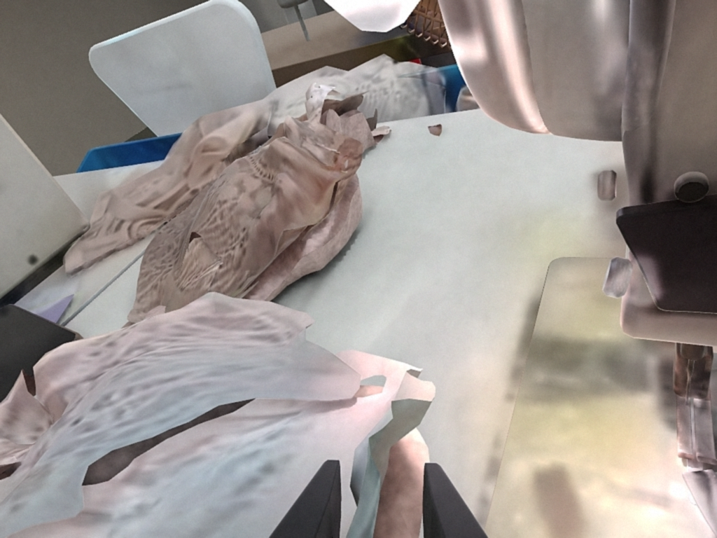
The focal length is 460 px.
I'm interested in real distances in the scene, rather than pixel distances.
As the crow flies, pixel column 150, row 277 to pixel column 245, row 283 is 12 cm.
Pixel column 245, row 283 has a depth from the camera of 32 cm.
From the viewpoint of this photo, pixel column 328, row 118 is 39 cm away.
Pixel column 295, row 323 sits 20 cm from the camera.
